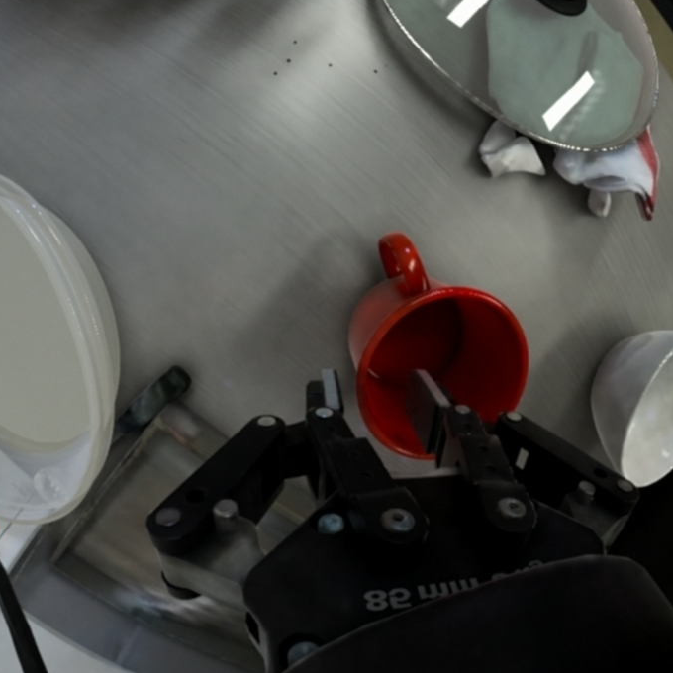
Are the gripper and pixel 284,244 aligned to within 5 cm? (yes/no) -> no
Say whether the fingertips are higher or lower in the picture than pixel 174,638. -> higher
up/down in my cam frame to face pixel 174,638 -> down
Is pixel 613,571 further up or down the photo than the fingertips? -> down
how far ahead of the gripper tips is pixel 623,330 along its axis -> 8.3 cm
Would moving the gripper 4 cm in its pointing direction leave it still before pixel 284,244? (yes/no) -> yes
